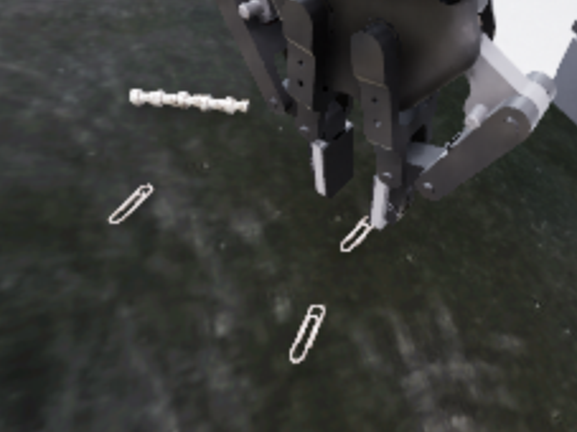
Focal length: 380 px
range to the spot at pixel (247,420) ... 0.183 metres
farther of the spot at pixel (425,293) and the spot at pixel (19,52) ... the spot at pixel (19,52)
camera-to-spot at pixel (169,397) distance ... 0.196 metres
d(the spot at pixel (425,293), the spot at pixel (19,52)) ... 0.356 metres
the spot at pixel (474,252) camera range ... 0.205 metres
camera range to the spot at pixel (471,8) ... 0.084 metres
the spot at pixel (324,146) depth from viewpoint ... 0.175 metres
